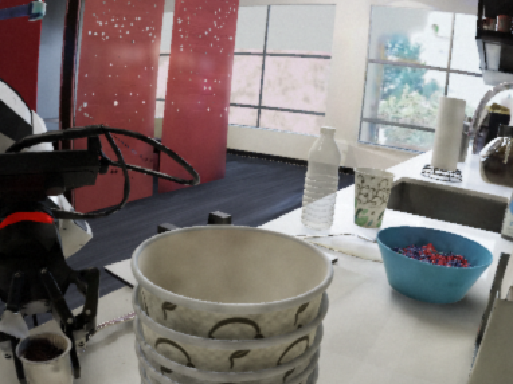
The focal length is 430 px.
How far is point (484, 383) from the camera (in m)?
0.35
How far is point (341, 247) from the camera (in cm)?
73.7
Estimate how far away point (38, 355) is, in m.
0.30
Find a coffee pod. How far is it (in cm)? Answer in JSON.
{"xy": [55, 377], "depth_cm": 29.7}
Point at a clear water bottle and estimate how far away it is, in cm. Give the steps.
Location: (322, 192)
Edge pixels: (315, 230), (327, 134)
Apparent size = √((327 − 315)² + (230 − 134)²) = 97 px
Physical size ≈ 18.4 cm
Depth = focal length × physical size / apparent size = 430 × 18.4 / 97 = 81.6 cm
